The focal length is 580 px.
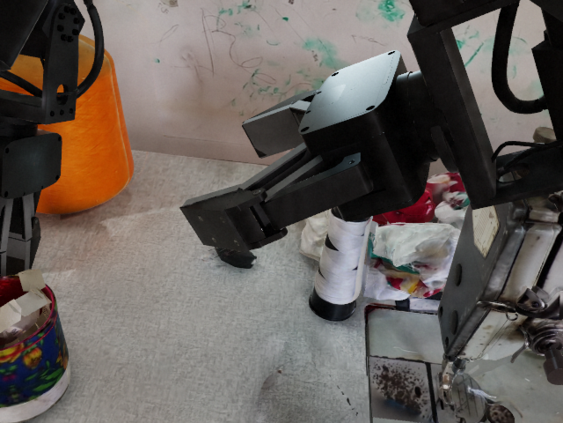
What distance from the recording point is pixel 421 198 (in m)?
0.571

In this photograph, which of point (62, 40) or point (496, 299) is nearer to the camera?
point (496, 299)

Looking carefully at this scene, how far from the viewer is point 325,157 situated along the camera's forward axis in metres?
0.279

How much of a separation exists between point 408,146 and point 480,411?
321 millimetres

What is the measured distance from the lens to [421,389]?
51.2 centimetres

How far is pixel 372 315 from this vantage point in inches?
22.78

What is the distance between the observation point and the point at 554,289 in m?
0.379

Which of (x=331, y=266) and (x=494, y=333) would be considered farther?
(x=331, y=266)

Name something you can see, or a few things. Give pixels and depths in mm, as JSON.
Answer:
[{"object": "white thread cone", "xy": [352, 243], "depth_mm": 512}]

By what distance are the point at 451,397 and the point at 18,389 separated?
0.356 meters

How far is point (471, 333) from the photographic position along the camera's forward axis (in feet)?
1.408

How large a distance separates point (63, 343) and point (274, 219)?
0.902 ft

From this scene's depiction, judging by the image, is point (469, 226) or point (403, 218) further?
point (403, 218)

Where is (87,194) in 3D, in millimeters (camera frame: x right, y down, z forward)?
(-211, -19, 626)

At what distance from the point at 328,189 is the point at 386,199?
0.032 meters

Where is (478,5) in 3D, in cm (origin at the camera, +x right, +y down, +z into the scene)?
(8.1, -8.4, 23.7)

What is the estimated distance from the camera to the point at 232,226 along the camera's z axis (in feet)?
0.924

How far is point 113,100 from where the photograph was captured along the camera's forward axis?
615 mm
